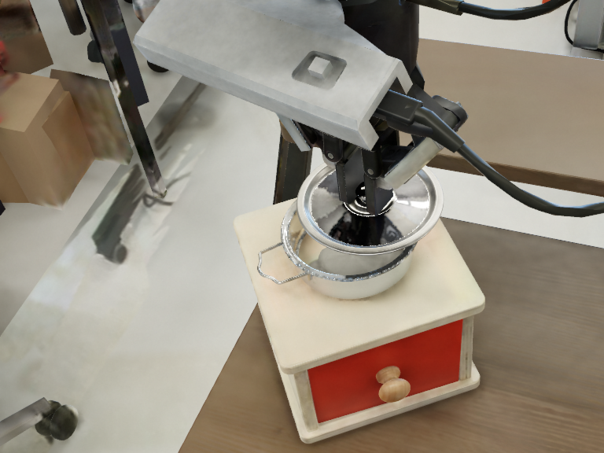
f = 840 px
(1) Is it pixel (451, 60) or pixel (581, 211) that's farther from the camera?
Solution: pixel (451, 60)
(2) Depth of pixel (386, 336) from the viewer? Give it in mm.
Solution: 570
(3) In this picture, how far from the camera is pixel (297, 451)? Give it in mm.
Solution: 641
